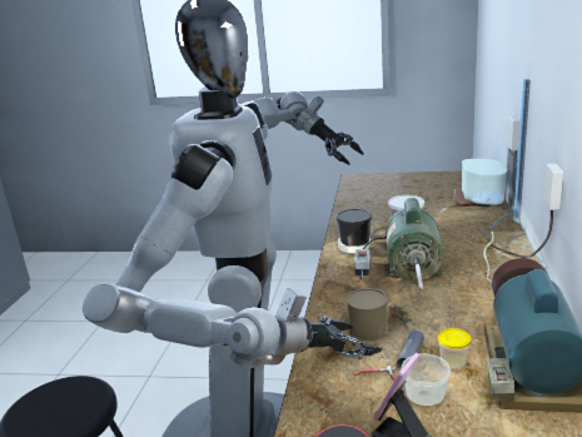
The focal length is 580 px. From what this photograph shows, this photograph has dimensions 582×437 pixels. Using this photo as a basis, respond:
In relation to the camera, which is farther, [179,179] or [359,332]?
[359,332]

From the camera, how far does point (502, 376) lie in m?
1.220

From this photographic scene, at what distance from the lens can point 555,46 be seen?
5.166 feet

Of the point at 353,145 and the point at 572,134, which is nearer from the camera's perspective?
the point at 572,134

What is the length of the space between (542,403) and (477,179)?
1.158m

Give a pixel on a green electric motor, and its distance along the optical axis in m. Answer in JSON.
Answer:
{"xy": [402, 247], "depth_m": 1.712}

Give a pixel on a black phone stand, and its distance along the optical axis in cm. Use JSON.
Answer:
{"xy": [412, 432], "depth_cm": 113.6}

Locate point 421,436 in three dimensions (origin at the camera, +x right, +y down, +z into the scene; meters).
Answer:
(0.259, 0.434, 1.142)

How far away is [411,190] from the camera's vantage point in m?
2.469

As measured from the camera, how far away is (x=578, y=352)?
1.152 metres

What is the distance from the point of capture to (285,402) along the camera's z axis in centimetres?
131.8

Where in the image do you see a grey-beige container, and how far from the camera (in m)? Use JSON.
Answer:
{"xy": [367, 328], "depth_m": 1.489}

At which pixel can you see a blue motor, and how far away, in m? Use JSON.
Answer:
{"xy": [518, 304], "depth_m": 1.263}

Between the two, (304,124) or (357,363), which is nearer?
(357,363)

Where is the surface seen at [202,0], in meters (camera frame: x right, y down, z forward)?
(-0.205, -0.505, 1.348)

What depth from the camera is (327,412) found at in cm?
127.4

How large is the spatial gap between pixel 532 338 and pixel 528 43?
1.151 meters

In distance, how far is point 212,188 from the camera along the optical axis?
1272 millimetres

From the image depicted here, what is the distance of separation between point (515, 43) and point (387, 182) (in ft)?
2.620

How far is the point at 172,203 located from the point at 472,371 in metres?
0.796

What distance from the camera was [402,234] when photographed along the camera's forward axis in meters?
1.696
